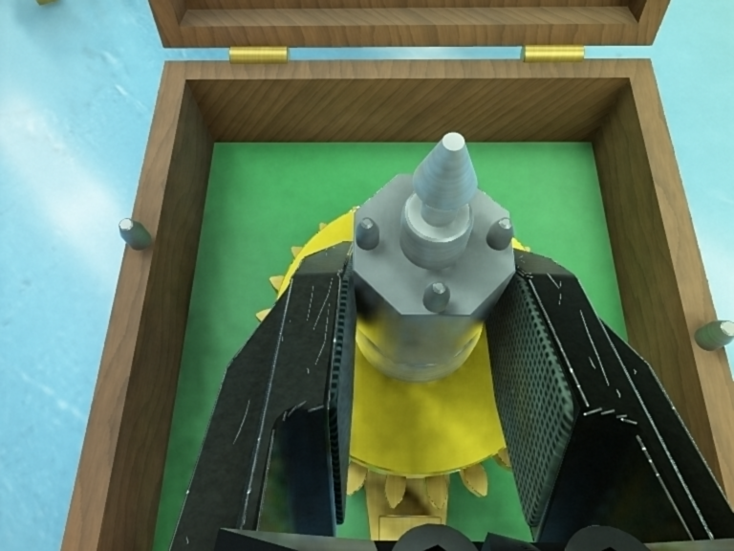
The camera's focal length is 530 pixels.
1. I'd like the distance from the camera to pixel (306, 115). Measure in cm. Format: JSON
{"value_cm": 17.8}
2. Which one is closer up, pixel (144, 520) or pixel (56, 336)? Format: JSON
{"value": "pixel (144, 520)"}
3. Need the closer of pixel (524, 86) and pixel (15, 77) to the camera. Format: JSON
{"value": "pixel (524, 86)"}
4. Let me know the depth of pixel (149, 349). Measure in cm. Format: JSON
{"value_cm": 13.8}
